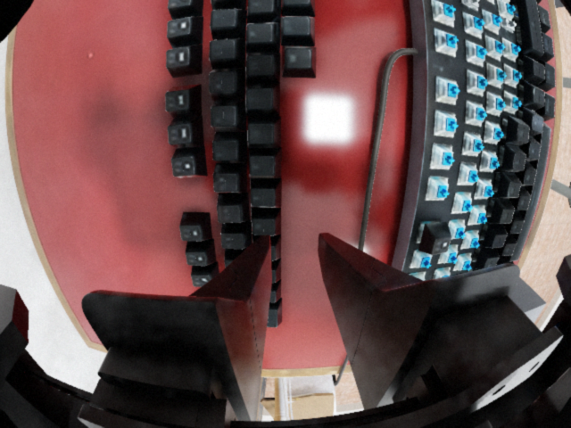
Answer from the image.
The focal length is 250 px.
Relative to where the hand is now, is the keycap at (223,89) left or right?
left

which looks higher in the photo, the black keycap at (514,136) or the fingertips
the black keycap at (514,136)

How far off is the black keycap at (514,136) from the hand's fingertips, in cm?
about 15.2 cm

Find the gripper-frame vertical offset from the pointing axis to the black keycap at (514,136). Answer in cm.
up by 6.0 cm

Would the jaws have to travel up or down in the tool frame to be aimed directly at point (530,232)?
down

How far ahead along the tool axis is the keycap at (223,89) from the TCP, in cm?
about 3.4 cm

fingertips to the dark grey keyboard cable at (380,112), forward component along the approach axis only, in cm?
about 3.5 cm

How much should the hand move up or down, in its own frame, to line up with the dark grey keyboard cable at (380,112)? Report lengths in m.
up by 0.059 m

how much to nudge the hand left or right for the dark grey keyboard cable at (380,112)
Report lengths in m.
right by 0.050 m

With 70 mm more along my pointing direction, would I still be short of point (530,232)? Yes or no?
no

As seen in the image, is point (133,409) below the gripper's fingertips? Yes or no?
yes

